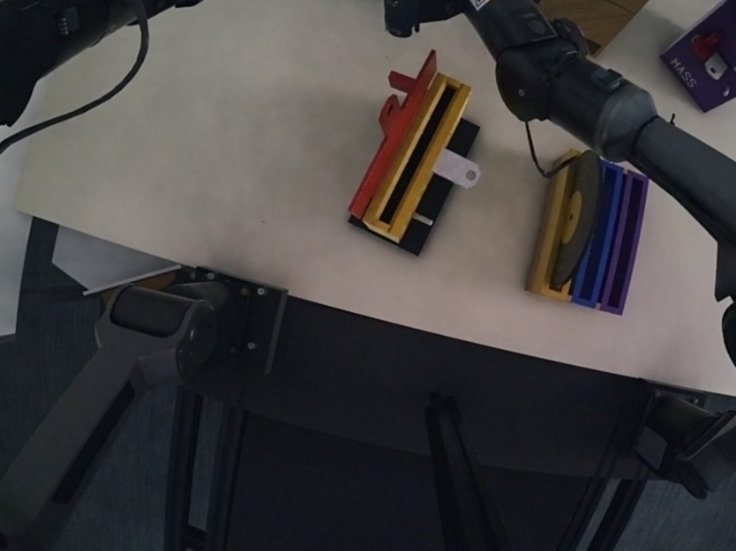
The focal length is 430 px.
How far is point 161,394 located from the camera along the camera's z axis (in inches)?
52.27

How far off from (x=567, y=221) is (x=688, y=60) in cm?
33.3

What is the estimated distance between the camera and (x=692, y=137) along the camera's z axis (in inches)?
7.50

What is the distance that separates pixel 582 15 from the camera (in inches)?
15.80

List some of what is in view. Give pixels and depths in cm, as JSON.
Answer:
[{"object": "yellow slotted box", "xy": [424, 180], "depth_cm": 38.9}, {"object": "record", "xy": [571, 249], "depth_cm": 38.4}]

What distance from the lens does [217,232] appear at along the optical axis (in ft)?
1.712

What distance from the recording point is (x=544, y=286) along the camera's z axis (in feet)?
1.414

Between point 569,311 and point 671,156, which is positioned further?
point 569,311

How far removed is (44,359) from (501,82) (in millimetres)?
1856

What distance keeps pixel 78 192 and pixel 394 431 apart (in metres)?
0.574

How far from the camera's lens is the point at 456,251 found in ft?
1.638

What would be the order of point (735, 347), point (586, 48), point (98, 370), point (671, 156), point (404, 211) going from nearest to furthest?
point (735, 347)
point (671, 156)
point (586, 48)
point (98, 370)
point (404, 211)

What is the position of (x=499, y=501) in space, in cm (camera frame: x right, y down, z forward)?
(17.5, 31.0, 50.6)

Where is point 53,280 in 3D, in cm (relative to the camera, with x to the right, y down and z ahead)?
(-123.7, 3.0, 135.8)

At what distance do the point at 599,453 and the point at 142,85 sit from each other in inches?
33.13

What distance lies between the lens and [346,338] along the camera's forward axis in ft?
1.687

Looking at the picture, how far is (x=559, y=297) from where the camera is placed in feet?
1.410

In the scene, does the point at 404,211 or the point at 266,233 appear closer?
the point at 404,211
